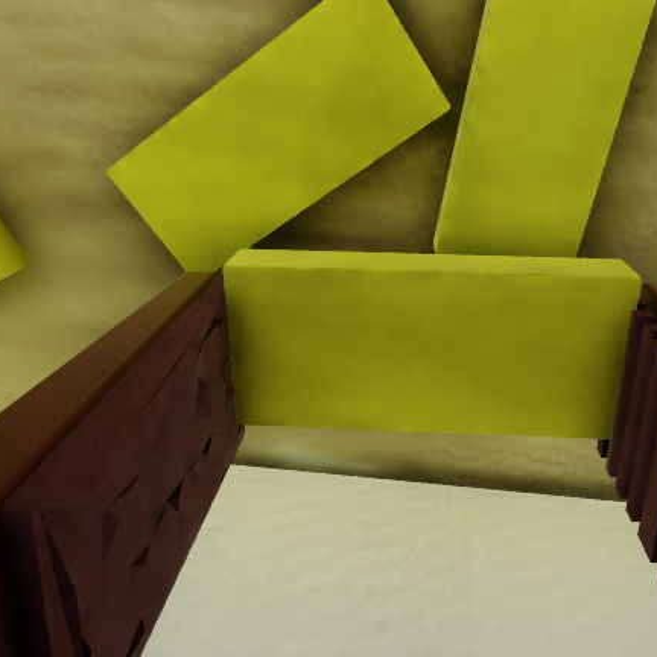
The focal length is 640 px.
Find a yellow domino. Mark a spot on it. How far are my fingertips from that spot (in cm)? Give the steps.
Where the fingertips would meet: pixel (424, 365), depth ≈ 7.9 cm
Yellow domino: pixel (393, 326), depth ≈ 7.2 cm
Ahead = object depth - fingertip depth = 7.2 - 7.9 = -0.7 cm
Right of the fingertips ≈ -0.4 cm
Down from the fingertips ≈ -0.5 cm
Distance = √(ahead² + right² + down²) = √((-0.7)² + (-0.4)² + (-0.5)²) = 0.9 cm
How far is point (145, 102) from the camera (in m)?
0.094
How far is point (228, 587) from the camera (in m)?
0.089
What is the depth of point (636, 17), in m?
0.080
